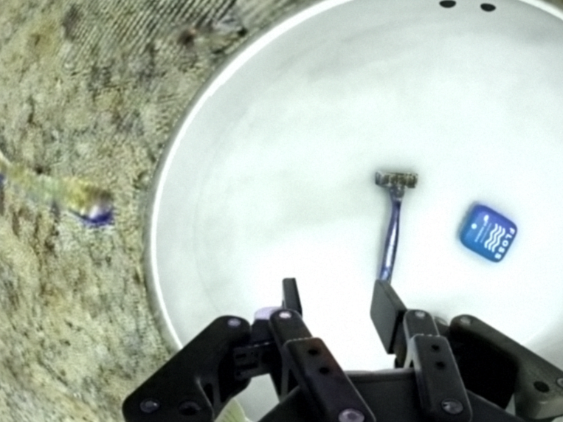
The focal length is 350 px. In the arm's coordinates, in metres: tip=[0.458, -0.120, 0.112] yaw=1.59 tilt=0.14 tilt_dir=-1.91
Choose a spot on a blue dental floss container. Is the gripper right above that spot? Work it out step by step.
Blue dental floss container: at (499, 233)
Going straight down, the gripper lands at: (328, 235)
Error right in the image: about 0.163 m
Error up in the image: about 0.016 m
Image right, in the arm's axes = (cos(yaw), sin(yaw)) = (cos(1.59), sin(1.59)) = (-0.019, 1.000)
Image up, in the arm's axes = (-sin(yaw), cos(yaw)) = (-1.000, -0.019)
Move = error right * image right + error up * image up = 0.163 * (-0.019, 1.000) + 0.016 * (-1.000, -0.019) = (-0.019, 0.163) m
Target = tip + move = (0.458, -0.120) + (-0.019, 0.163) = (0.439, 0.043) m
Distance to move = sqrt((-0.019)^2 + 0.163^2) = 0.164 m
Lined up (within 0.02 m)? 0.164 >= 0.02, so no
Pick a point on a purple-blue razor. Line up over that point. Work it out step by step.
Purple-blue razor: at (402, 178)
Going straight down, the gripper lands at: (328, 235)
Error right in the image: about 0.062 m
Error up in the image: about 0.055 m
Image right, in the arm's axes = (cos(yaw), sin(yaw)) = (cos(1.59), sin(1.59)) = (-0.019, 1.000)
Image up, in the arm's axes = (-sin(yaw), cos(yaw)) = (-1.000, -0.019)
Move = error right * image right + error up * image up = 0.062 * (-0.019, 1.000) + 0.055 * (-1.000, -0.019) = (-0.056, 0.061) m
Target = tip + move = (0.458, -0.120) + (-0.056, 0.061) = (0.402, -0.059) m
Distance to move = sqrt((-0.056)^2 + 0.061^2) = 0.083 m
Lined up already (within 0.02 m)? 0.083 >= 0.02, so no
